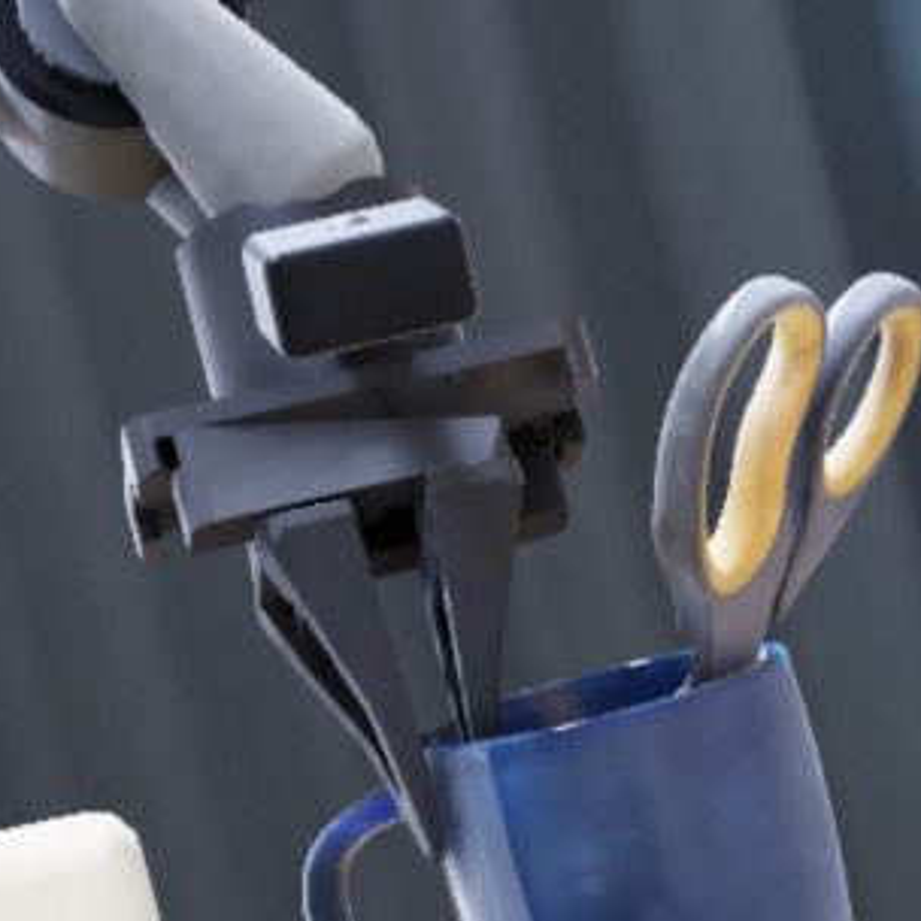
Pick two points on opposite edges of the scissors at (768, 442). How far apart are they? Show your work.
Real size ≈ 8.1 cm
Endpoints: (675, 629), (843, 293)
Apparent size = √((843 − 675)² + (629 − 293)²) = 376 px
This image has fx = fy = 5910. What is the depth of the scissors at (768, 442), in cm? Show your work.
Distance from the camera = focal length × real size / apparent size = 5910 × 8.1 / 376 = 127.3 cm
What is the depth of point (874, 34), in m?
2.76
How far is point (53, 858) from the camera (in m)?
2.15
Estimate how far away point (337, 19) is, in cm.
278.4
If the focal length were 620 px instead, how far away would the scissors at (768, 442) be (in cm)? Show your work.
Distance from the camera = focal length × real size / apparent size = 620 × 8.1 / 376 = 13.4 cm
